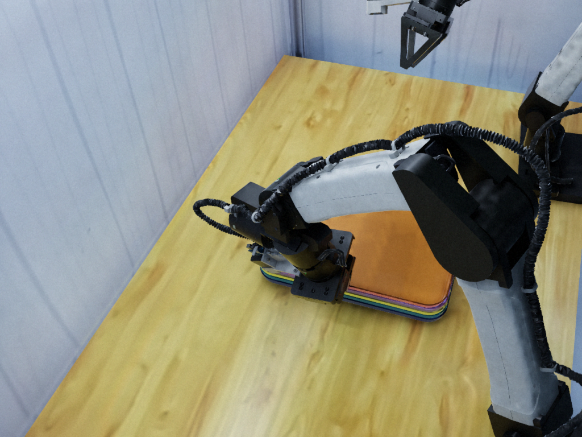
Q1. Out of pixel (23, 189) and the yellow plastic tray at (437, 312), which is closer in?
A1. Pixel (23, 189)

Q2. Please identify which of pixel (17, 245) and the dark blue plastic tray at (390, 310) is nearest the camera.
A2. Pixel (17, 245)

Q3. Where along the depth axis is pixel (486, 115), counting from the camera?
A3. Approx. 136.4 cm

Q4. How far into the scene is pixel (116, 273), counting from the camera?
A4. Approx. 105.4 cm

